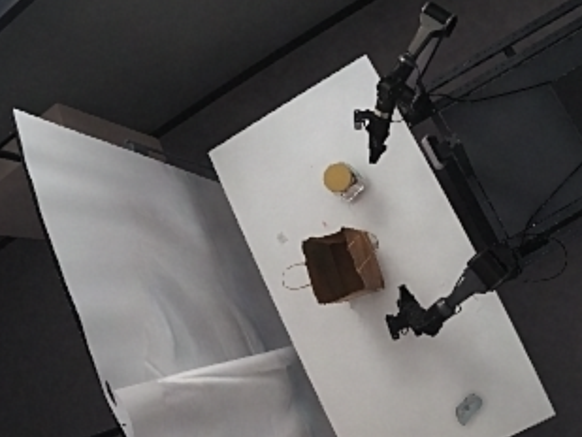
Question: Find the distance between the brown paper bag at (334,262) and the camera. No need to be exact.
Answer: 6 ft

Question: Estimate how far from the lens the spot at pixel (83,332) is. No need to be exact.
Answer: 4 ft

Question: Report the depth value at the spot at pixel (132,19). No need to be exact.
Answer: 7 ft

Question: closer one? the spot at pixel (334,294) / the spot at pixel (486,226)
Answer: the spot at pixel (334,294)

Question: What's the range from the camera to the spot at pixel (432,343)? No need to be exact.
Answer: 6 ft

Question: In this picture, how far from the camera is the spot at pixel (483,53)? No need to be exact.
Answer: 6 ft

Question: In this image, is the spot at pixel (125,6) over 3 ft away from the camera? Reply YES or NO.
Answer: YES

